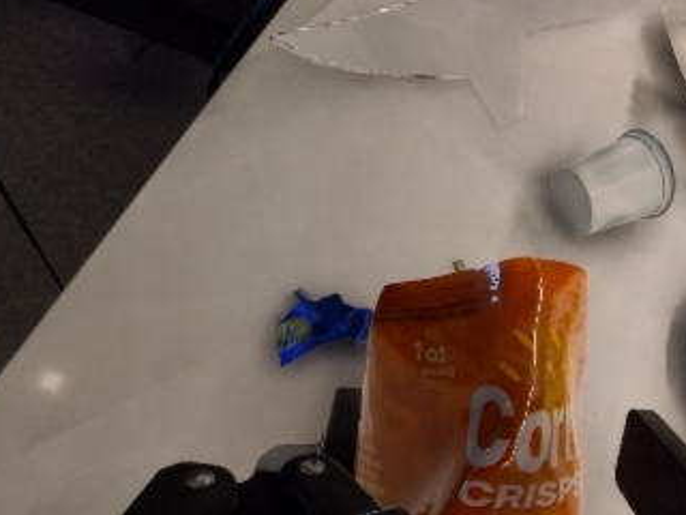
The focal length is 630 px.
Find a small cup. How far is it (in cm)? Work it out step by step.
Location: (639, 181)
Opposite edges: (557, 216), (670, 159)
Size in the image = √((670 − 557)² + (216 − 159)²) = 127 px
Physical size ≈ 6.2 cm
Depth = focal length × physical size ÷ size in the image = 630 × 6.2 ÷ 127 = 30.8 cm
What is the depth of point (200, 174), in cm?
31.7
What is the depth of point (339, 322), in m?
0.281
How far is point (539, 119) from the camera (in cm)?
38.0
